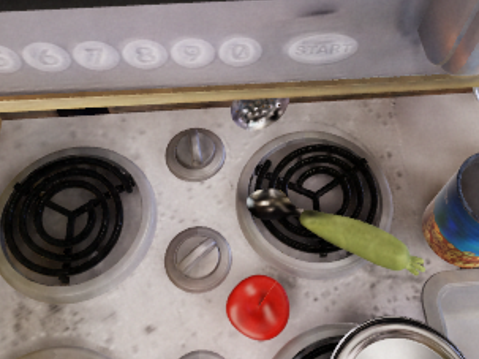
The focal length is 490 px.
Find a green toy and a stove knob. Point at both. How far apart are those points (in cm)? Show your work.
Green toy: pixel (356, 239), depth ≈ 37.3 cm
Stove knob: pixel (193, 260), depth ≈ 37.6 cm
Difference across the image ≈ 12.5 cm
Depth difference = 37.6 − 37.3 = 0.3 cm
Distance = √(difference across the image² + depth difference²) = √(12.5² + 0.3²) = 12.5 cm
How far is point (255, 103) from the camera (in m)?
0.394
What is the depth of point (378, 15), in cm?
16.1
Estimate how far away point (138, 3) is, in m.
0.149
